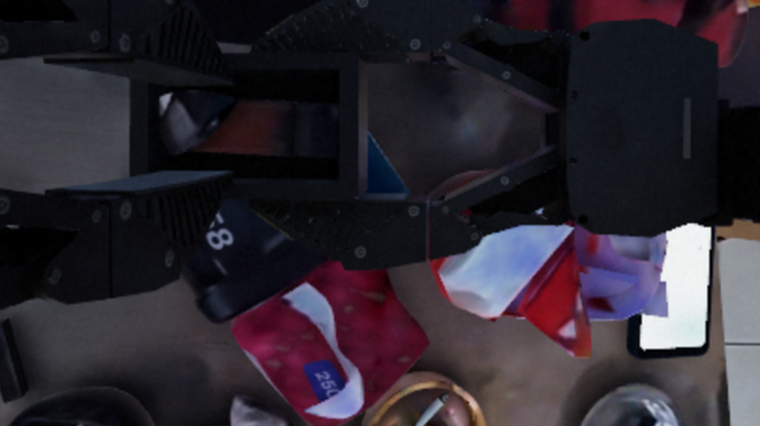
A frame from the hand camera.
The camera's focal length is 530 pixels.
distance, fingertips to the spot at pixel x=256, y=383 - 25.8 centimeters.
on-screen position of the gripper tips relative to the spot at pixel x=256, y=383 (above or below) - Above.
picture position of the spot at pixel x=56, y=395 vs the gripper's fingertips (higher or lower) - Lower.
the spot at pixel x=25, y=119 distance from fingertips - 21.8 centimeters.
